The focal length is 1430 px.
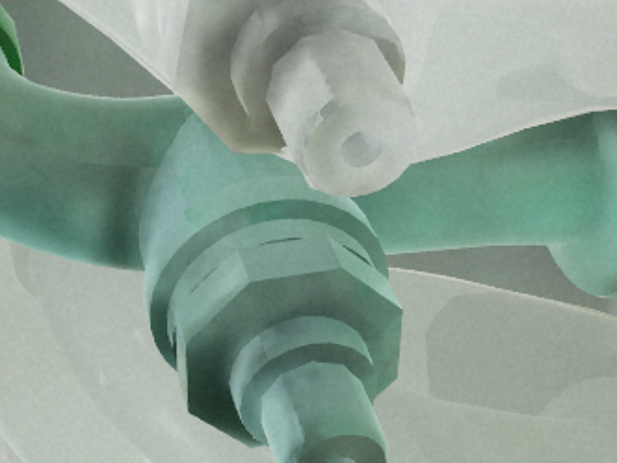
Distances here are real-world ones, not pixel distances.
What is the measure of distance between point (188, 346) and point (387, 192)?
33 millimetres

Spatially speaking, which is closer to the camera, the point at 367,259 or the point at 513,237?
the point at 367,259

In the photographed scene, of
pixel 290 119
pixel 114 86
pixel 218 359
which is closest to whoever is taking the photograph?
pixel 290 119

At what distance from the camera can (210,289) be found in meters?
0.129

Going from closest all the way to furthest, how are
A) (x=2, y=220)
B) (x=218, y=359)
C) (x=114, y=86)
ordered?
(x=218, y=359)
(x=2, y=220)
(x=114, y=86)

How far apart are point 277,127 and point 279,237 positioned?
0.075 ft

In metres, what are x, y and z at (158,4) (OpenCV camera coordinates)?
(-0.012, -0.018, 0.114)

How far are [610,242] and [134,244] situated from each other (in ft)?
0.172

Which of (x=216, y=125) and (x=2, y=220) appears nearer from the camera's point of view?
(x=216, y=125)

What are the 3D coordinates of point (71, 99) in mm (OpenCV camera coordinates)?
(-25, -14, 151)

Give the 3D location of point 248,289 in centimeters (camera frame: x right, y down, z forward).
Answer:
(-0.5, 0.5, 12.6)

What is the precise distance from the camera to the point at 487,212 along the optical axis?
15.5 cm

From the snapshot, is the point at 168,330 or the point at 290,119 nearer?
the point at 290,119

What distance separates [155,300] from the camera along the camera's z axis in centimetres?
13.5

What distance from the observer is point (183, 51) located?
0.109 metres

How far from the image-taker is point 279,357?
0.125 meters

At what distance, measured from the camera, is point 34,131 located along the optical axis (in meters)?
0.147

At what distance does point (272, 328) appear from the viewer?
0.127 metres

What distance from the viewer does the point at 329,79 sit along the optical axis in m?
0.100

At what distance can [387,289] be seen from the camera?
0.134 m
